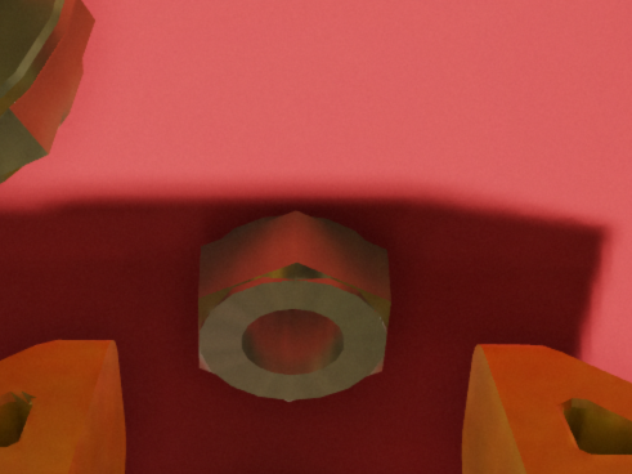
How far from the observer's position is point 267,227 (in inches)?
4.09

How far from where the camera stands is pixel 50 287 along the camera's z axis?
0.110 meters

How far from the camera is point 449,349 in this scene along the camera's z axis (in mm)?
117

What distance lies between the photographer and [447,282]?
11.1 centimetres

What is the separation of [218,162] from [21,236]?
16mm

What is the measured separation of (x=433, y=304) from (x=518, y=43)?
26 mm

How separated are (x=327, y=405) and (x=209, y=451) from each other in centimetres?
1.2

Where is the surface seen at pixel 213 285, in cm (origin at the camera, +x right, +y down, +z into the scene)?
(-0.7, 0.3, 10.3)

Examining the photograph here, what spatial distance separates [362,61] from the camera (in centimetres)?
9.5

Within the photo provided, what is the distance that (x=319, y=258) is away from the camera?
0.334ft

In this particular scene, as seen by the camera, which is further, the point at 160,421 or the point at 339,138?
the point at 160,421

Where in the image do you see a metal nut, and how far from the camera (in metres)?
[340, 298], 0.102 metres

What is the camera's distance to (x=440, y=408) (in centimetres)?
12.2

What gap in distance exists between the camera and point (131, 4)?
0.301 feet

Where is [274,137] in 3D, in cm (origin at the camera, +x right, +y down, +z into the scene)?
(-0.3, -0.7, 10.0)

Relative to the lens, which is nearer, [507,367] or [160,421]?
[507,367]
